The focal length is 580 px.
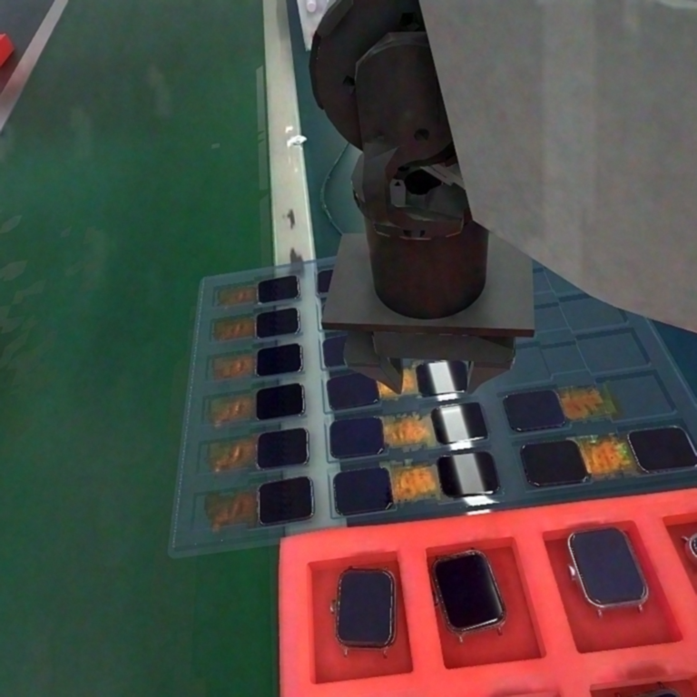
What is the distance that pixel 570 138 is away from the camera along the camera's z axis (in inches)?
5.06

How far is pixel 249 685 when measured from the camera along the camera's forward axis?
0.341 meters

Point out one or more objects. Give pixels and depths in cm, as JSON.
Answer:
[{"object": "finished watch", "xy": [368, 601], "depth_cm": 33.5}, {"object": "plastic screen tray", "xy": [592, 332], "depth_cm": 45.9}]

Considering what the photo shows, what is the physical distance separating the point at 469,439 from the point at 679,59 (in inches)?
13.34

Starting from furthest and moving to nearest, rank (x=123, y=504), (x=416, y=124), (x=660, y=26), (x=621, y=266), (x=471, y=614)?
(x=123, y=504) → (x=471, y=614) → (x=416, y=124) → (x=621, y=266) → (x=660, y=26)

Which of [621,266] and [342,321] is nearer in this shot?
[621,266]

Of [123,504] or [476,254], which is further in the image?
[123,504]

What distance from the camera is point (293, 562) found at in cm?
35.4

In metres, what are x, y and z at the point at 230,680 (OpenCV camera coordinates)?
(-0.070, 0.197, 0.344)

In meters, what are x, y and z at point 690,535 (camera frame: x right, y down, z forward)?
(0.204, 0.111, 0.347)

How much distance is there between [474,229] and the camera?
0.245 metres

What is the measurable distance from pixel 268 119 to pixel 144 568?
0.579 m

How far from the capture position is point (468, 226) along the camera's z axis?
0.241 metres

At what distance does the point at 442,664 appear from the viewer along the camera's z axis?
1.011ft

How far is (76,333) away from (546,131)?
1.704 feet

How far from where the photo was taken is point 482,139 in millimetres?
158

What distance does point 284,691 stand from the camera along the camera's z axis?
31.0 centimetres

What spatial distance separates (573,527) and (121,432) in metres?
0.344
